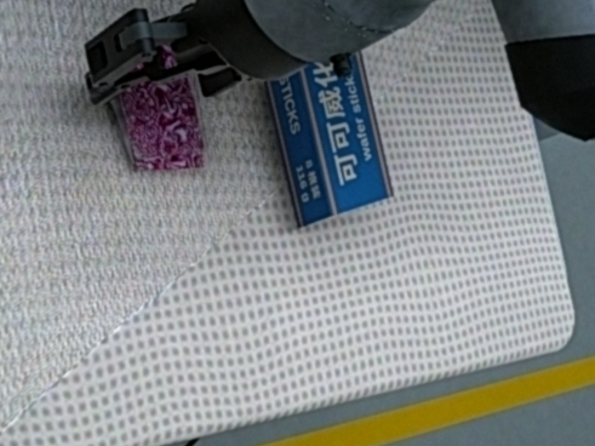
the spot at pixel column 210, row 39 camera depth: 566 mm
distant one of the spot at pixel column 43, row 312, the spot at pixel column 310, row 201: The spot at pixel column 310, row 201
viewer distance to the spot at pixel column 15, row 181: 634 mm
camera range to the spot at pixel column 467, row 327: 829 mm
farther of the spot at pixel column 19, row 371 and the spot at pixel column 355, row 233: The spot at pixel column 355, row 233
